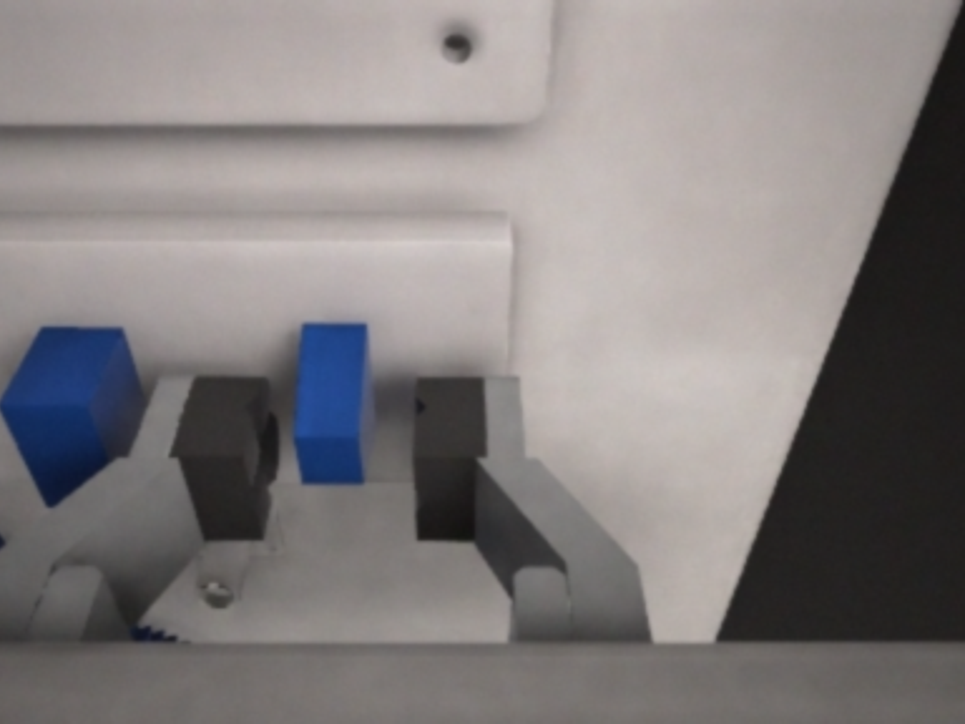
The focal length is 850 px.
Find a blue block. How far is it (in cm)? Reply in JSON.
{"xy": [325, 383], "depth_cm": 11.6}
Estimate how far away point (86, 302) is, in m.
0.119
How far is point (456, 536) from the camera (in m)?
0.118
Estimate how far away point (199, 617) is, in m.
0.188
